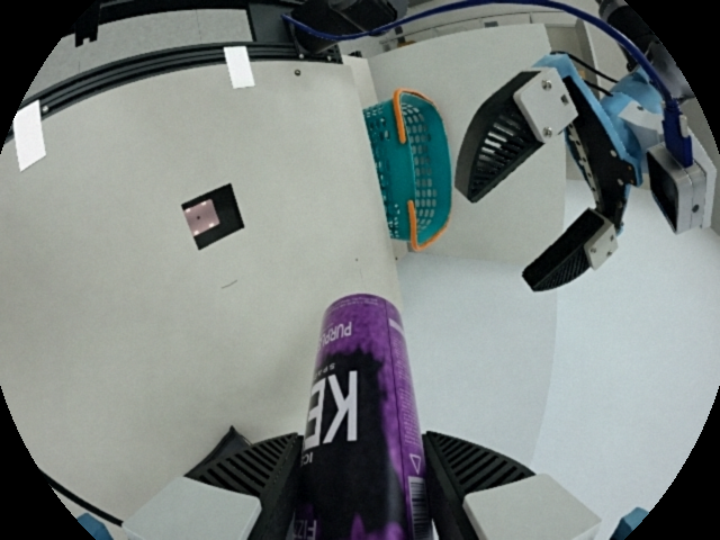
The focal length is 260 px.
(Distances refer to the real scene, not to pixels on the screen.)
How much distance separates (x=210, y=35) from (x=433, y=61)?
1111 millimetres

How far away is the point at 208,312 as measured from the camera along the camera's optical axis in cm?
28.3

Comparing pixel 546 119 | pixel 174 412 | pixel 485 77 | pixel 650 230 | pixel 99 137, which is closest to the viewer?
pixel 546 119

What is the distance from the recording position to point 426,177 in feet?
2.362

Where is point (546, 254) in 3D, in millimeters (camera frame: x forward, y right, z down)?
(180, 156, -13)

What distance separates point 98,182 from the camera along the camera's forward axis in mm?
156

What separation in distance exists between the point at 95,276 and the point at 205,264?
13.7 centimetres

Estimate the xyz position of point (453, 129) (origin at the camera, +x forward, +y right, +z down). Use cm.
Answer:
(63.5, 26.7, -39.9)

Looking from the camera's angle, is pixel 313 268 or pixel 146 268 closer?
pixel 146 268

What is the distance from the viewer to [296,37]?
29.7 centimetres

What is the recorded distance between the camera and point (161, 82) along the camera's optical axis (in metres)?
0.179

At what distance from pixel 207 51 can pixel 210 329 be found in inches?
14.35

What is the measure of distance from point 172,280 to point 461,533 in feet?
1.048

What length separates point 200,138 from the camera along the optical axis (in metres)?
0.240

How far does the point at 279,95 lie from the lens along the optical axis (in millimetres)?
309

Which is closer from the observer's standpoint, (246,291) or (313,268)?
(246,291)

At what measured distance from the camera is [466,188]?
0.443 ft
